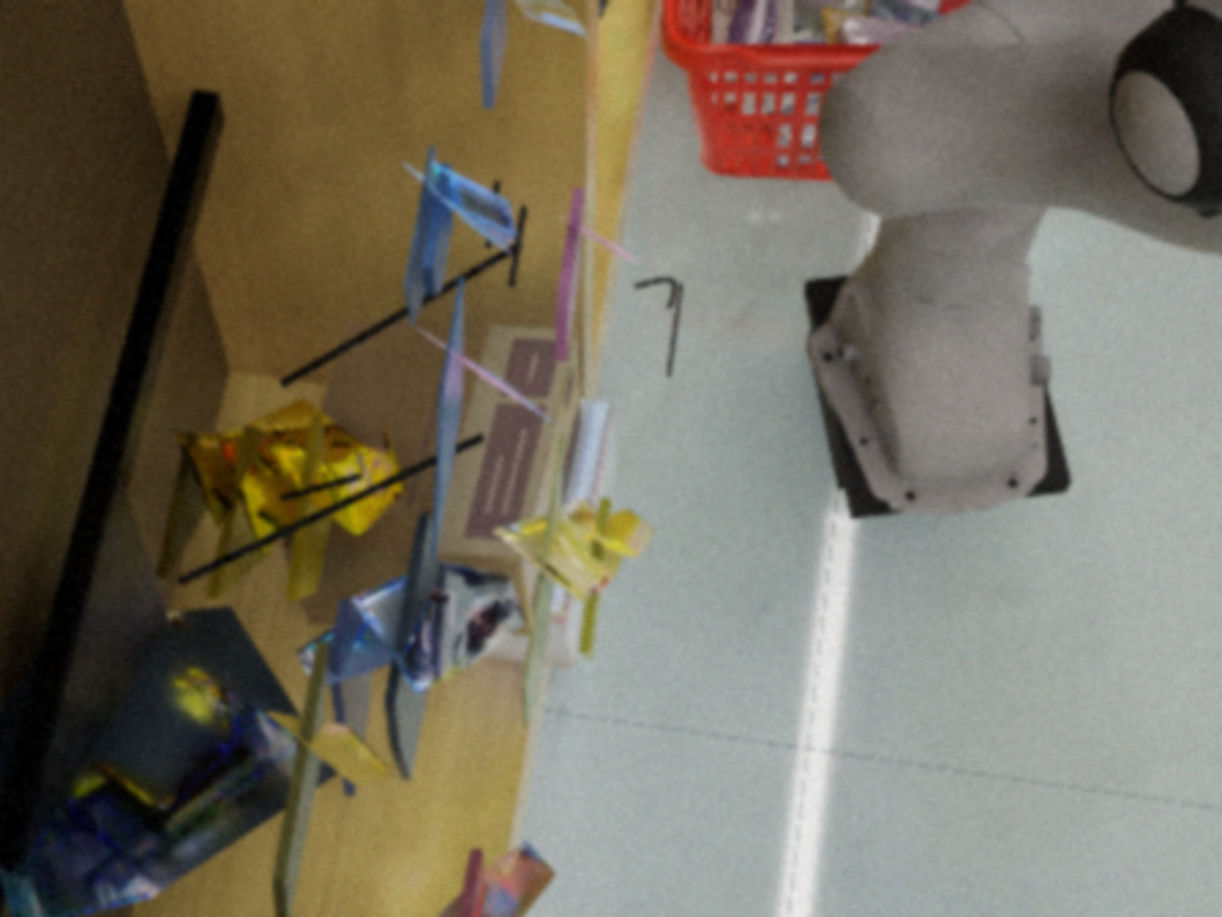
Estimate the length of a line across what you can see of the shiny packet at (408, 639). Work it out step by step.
Actual size ≈ 7.3 cm
Opposite edges: (352, 599), (454, 673)
Size in pixels = sqrt((454 - 352)^2 + (673 - 599)^2) = 126 px
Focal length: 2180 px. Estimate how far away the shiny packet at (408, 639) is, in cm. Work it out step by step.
Distance = focal length * actual size / size in pixels = 2180 * 7.3 / 126 = 126.3 cm
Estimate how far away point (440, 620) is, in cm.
125.1
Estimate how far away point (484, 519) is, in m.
1.39
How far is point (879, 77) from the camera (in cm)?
136.2
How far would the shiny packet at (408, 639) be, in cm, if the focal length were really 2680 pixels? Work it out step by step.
Distance = focal length * actual size / size in pixels = 2680 * 7.3 / 126 = 155.3 cm
